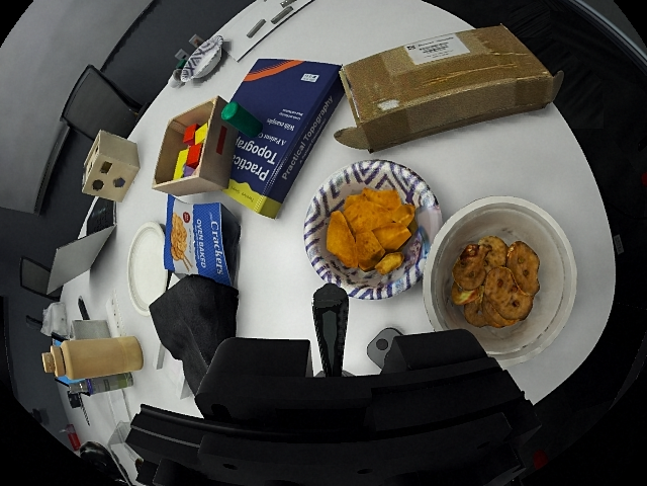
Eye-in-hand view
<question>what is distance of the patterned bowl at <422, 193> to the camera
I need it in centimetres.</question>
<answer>About 25.0 centimetres from the camera.</answer>
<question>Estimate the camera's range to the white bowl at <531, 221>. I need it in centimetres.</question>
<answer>Maybe 19.0 centimetres.</answer>
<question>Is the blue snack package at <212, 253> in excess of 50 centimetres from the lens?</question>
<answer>no</answer>
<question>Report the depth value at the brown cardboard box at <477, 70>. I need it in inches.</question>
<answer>8.3 inches from the camera.</answer>
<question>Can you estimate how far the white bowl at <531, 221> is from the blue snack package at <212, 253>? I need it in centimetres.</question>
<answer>Just about 40.8 centimetres.</answer>
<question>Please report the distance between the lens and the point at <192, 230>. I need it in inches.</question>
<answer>It's about 15.1 inches away.</answer>
